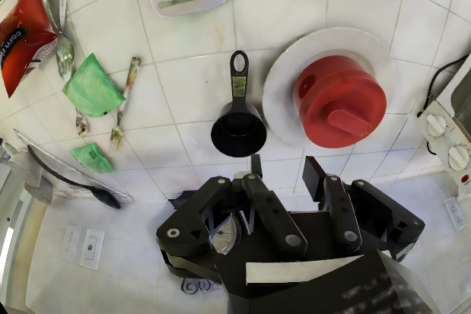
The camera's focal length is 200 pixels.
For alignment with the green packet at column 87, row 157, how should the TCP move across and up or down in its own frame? left 36.9 cm; down 6.1 cm
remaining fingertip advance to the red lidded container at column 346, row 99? 6.8 cm
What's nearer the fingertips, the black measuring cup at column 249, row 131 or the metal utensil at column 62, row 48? the black measuring cup
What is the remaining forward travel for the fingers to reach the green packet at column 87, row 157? 15.1 cm
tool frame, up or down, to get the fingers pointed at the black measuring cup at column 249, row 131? down
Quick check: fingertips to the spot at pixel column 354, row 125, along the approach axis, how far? 7.0 cm
